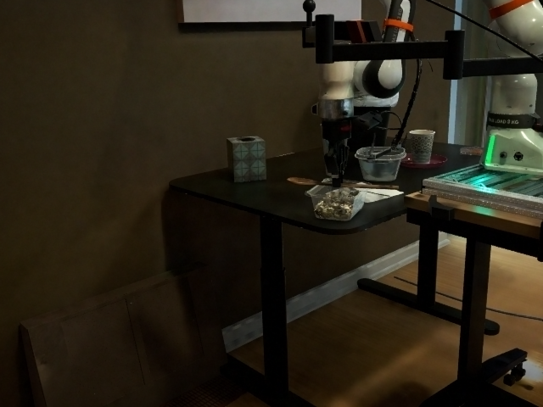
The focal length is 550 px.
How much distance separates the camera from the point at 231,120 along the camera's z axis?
2047 millimetres

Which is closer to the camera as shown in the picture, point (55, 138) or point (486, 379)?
point (55, 138)

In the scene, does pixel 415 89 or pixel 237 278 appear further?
pixel 237 278

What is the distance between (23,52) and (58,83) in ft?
0.40

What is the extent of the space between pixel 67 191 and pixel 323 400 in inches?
42.60

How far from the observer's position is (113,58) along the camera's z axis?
5.552ft

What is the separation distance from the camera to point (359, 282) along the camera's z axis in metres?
2.69

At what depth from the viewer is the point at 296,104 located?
226.2 cm

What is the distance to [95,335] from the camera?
1.73 meters

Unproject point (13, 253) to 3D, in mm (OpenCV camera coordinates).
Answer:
(-749, 144, 1595)

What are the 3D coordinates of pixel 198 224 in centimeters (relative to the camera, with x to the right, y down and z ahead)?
(-27.1, 7.7, 203.0)

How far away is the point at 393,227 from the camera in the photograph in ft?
9.55

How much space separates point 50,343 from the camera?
5.365 ft

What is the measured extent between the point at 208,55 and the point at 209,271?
0.80m

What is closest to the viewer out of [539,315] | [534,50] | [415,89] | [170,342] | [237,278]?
[415,89]

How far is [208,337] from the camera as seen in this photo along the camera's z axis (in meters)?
2.00

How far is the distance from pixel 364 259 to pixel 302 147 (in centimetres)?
77.0
